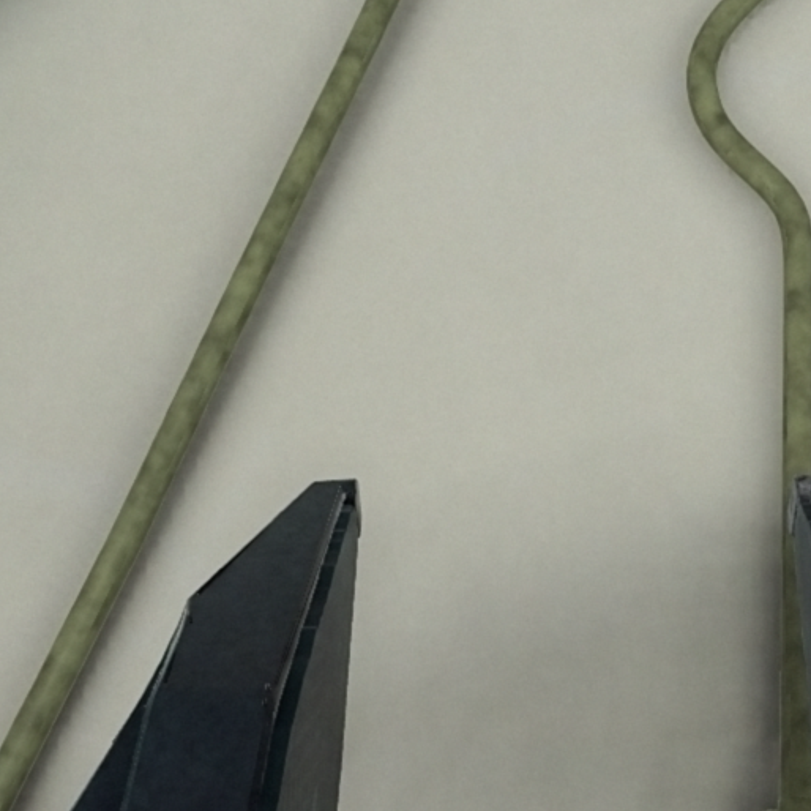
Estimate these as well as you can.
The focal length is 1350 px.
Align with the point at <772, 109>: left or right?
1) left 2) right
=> 2
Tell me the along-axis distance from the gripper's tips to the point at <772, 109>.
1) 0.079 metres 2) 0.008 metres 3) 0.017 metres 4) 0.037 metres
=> 1
